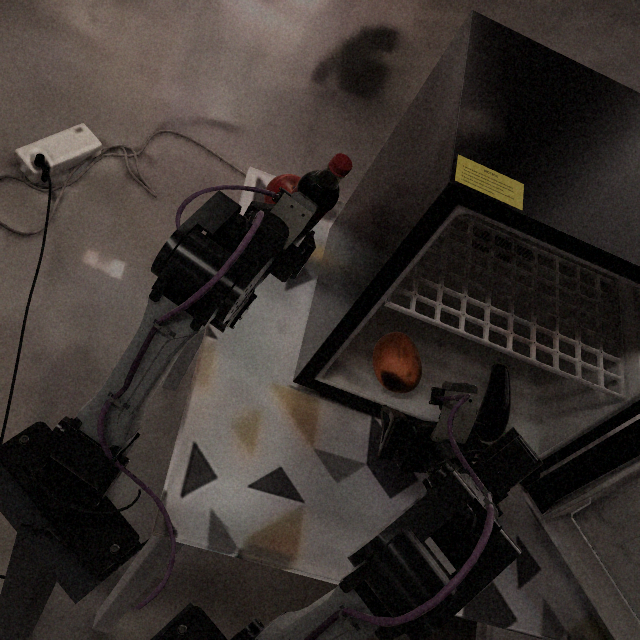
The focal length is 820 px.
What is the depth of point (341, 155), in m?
1.16
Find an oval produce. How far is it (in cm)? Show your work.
Pixel: (398, 358)
Opposite edges: (390, 333), (403, 393)
Apparent span = sqrt((403 - 390)^2 + (393 - 333)^2) = 61 px
Real span: about 9.2 cm
Depth = focal length * real span / apparent span = 820 * 9.2 / 61 = 123.7 cm
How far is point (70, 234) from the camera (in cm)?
214.3
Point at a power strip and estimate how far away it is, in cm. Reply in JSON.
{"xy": [39, 159], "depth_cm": 213.3}
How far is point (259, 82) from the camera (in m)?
2.71
